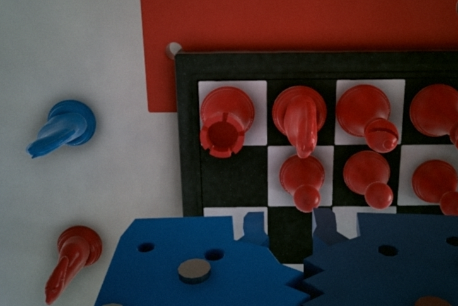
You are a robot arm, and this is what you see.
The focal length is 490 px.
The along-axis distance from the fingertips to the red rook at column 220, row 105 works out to 0.9 inches.
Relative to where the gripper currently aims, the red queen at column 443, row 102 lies 2.2 inches to the right and 1.1 inches up.
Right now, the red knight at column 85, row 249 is 3.2 inches from the gripper tips.
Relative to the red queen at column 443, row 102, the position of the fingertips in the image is lower.
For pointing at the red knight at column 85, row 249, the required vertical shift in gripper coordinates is down.
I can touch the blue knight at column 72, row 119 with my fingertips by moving 2.4 inches to the left, 0.7 inches up and 1.5 inches forward.
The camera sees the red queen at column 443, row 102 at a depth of 5.7 inches.
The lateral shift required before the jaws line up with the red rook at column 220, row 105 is 0.4 inches to the left.
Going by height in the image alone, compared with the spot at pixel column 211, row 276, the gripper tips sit higher.
